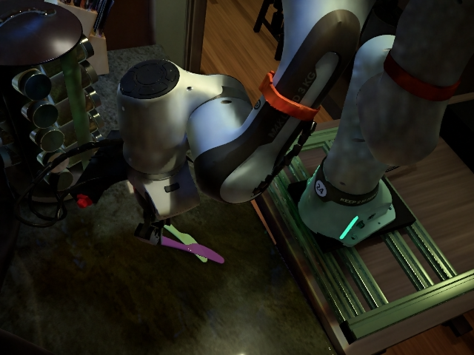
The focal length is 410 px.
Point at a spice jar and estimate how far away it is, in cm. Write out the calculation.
Pixel: (28, 86)
Opposite edges: (24, 96), (40, 71)
Apparent size = √((40 - 24)² + (96 - 71)²) = 30 px
True size ≈ 4.4 cm
Depth = focal length × true size / apparent size = 410 × 4.4 / 30 = 60.1 cm
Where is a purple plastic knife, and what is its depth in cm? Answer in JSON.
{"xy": [189, 248], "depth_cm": 81.3}
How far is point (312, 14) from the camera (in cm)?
38.8
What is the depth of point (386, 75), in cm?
57.8
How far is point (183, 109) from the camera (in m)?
0.495
